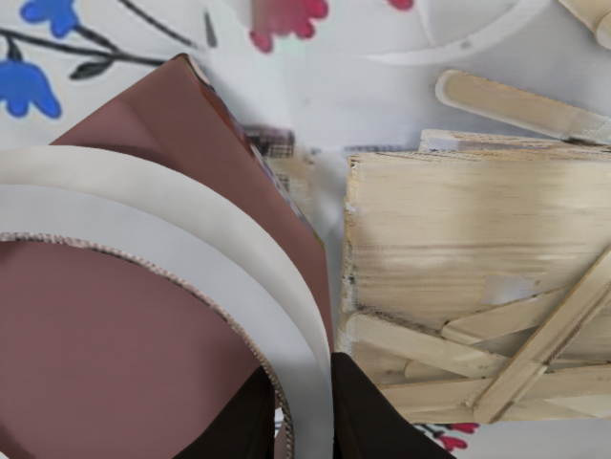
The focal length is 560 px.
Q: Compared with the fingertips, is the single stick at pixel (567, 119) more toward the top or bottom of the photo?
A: Top.
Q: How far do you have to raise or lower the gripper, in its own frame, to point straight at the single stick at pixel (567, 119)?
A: Up 3 cm.
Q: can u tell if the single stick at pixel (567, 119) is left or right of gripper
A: Right.
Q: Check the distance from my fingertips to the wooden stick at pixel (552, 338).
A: 9 cm.
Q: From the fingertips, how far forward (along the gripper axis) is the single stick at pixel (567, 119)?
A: 8 cm.
